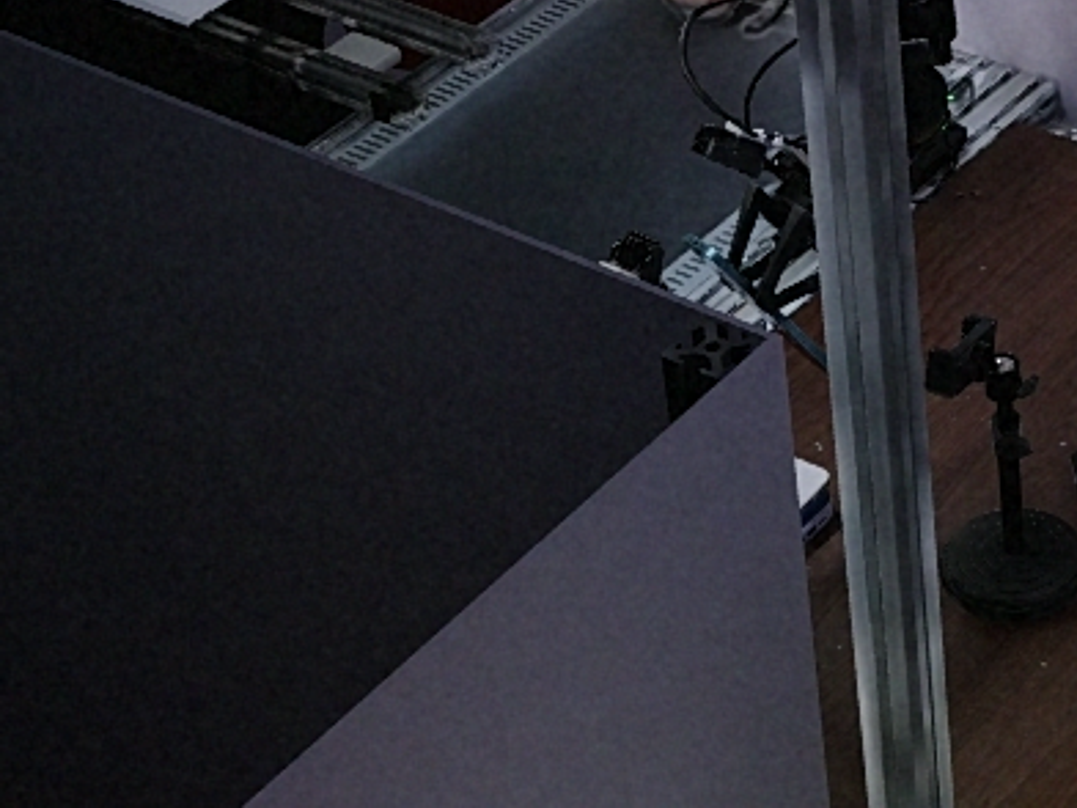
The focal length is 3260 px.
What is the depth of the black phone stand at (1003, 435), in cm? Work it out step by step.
Actual span ≈ 22.6 cm
Endpoints: (993, 319), (1020, 620)
Span in the image = √((1020 − 993)² + (620 − 319)²) = 302 px
Distance = focal length × actual span ÷ span in the image = 3260 × 22.6 ÷ 302 = 244.0 cm
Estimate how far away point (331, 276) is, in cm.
143.3
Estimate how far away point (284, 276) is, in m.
1.456
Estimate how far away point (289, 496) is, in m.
1.554
